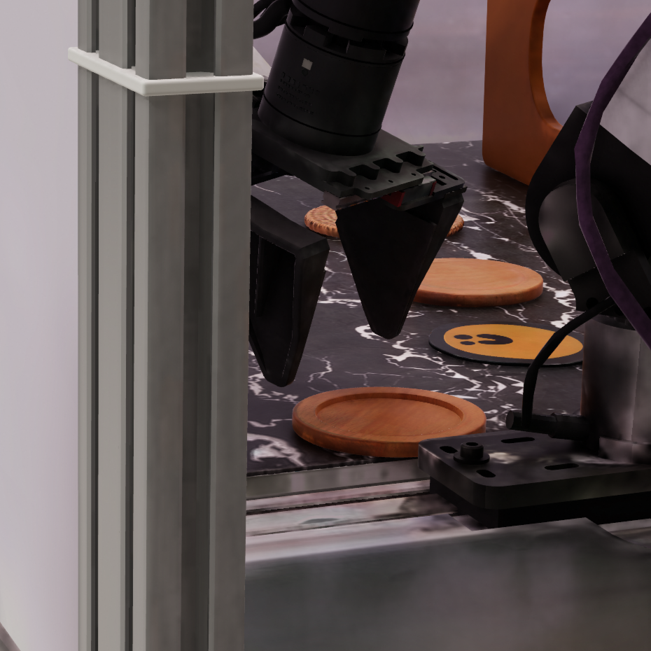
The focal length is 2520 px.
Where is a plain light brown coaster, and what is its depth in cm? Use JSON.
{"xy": [528, 283], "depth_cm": 142.4}
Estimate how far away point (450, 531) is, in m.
1.038
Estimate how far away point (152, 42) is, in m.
0.650
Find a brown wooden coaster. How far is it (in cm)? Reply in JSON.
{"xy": [346, 415], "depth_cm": 117.9}
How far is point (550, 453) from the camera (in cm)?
108.8
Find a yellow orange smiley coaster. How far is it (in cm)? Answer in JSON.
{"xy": [475, 341], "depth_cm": 132.1}
